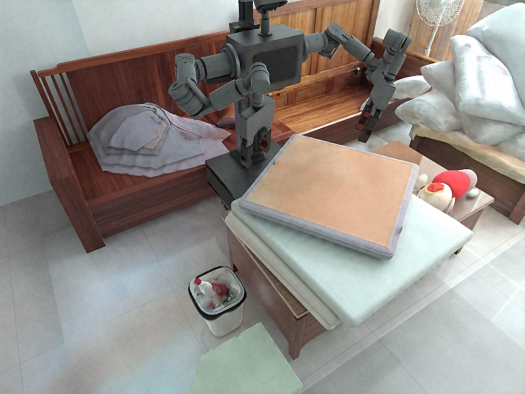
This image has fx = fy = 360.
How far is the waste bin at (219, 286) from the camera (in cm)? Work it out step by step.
True span ≈ 34.5 cm
Edge pixels: (205, 271), (237, 327)
Apparent span = √((237 - 205)² + (327 - 271)²) = 64 px
Depth = focal length · true span / apparent span = 360 · 34.5 / 64 = 194.1 cm
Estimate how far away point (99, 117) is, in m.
2.568
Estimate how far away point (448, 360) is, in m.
1.769
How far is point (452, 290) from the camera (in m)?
2.069
